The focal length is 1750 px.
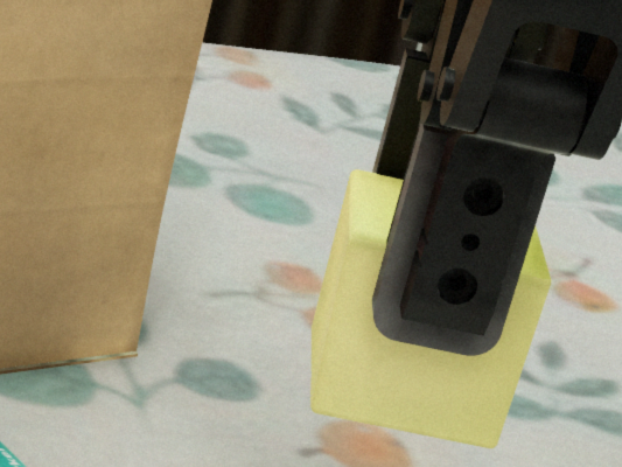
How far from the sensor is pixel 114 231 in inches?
16.64

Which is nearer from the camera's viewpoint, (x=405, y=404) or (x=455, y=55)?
(x=455, y=55)

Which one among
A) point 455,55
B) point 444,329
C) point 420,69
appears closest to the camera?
point 455,55

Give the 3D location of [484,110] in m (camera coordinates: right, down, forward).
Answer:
(0.025, -0.018, 0.254)

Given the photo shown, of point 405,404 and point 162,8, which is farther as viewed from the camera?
point 162,8

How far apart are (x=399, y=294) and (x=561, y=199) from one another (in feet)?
1.179

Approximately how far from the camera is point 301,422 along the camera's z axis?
432mm

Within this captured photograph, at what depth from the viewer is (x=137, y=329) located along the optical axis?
440 mm

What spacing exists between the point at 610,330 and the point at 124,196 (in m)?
0.183

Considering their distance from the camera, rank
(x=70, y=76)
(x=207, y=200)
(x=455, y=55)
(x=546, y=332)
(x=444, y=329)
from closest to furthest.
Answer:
(x=455, y=55) < (x=444, y=329) < (x=70, y=76) < (x=546, y=332) < (x=207, y=200)

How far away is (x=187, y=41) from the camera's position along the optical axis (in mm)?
410

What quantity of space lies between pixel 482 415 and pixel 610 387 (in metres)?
0.198

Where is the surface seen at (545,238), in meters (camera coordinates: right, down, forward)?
(0.080, 0.002, 0.598)

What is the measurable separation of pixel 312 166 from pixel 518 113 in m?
0.358

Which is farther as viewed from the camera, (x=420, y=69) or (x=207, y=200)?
(x=207, y=200)

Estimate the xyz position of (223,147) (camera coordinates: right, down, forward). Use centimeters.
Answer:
(-3.0, -3.0, 60.4)

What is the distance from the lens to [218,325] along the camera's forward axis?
1.546 ft

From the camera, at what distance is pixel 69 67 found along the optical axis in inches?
15.36

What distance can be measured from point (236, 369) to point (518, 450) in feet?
0.245

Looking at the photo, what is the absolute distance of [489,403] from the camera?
1.002 feet

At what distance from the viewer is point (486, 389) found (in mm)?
304

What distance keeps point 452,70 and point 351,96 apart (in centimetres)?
43.6

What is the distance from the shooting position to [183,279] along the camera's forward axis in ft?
1.619
